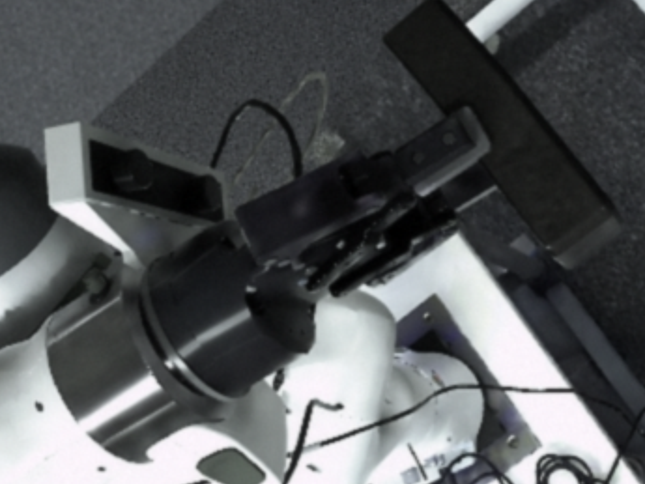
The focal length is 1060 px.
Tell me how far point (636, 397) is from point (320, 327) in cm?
109.8

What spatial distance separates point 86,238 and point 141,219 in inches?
3.31

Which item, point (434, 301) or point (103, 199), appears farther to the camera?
point (434, 301)

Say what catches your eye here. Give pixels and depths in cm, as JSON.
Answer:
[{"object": "black whiteboard eraser", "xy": [460, 71], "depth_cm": 43.9}]

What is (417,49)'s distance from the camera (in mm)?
447

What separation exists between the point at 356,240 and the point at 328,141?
1.999m

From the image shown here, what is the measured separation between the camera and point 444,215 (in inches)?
19.11

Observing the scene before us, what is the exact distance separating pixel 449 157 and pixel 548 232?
5.0 centimetres

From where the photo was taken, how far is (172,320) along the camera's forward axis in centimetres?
46.8

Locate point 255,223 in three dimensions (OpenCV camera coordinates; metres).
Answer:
(-0.027, -0.007, 0.423)

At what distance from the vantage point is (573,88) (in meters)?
2.202

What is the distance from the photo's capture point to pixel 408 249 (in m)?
0.485

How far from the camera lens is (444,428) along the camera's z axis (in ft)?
4.332

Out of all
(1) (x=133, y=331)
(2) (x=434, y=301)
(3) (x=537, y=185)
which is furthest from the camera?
(2) (x=434, y=301)

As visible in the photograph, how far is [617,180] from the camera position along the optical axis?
2.140 meters

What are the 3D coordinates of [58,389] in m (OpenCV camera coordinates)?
(-0.120, 0.067, 0.483)

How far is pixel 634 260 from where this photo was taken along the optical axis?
82.96 inches
